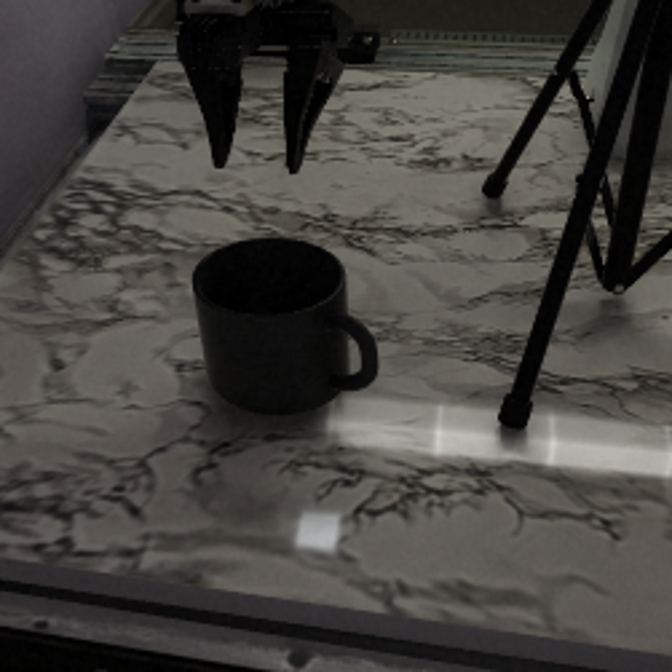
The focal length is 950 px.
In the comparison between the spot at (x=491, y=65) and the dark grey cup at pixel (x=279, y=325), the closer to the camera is the dark grey cup at pixel (x=279, y=325).
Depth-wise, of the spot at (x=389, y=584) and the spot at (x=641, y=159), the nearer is the spot at (x=389, y=584).
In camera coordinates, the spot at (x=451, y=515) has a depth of 56.5 cm.
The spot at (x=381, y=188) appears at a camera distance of 85.8 cm.
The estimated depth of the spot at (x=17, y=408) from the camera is 63.6 cm.
